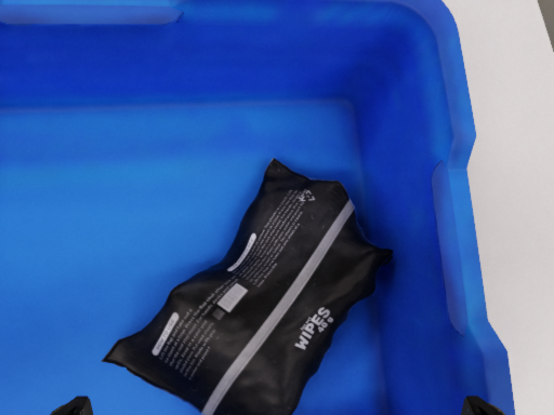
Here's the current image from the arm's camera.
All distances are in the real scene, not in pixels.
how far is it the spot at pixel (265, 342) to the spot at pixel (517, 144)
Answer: I'd say 0.197 meters.
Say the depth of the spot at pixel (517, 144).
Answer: 0.307 meters, roughly.
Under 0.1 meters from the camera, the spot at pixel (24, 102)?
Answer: no
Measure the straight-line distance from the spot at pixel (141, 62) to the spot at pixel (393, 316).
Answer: Approximately 0.178 meters.
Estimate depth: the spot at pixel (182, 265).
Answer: That's 0.262 meters.
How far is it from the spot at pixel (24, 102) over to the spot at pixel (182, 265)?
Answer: About 0.117 meters.
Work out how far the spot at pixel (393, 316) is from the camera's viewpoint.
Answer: Roughly 0.259 meters.
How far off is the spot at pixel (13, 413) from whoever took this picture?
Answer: Maybe 0.239 meters.
